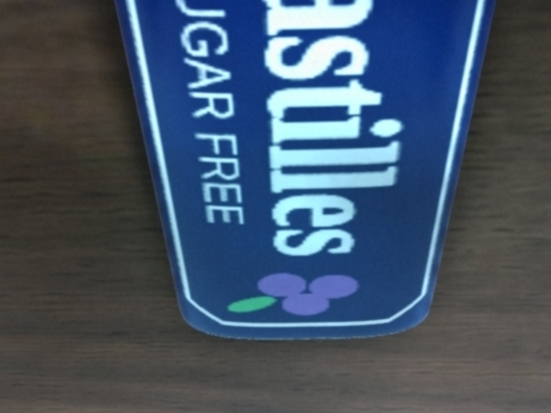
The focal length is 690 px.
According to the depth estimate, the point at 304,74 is 7.2cm from the camera.
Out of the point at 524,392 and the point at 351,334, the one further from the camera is the point at 524,392.
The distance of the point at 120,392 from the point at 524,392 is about 9.3cm.
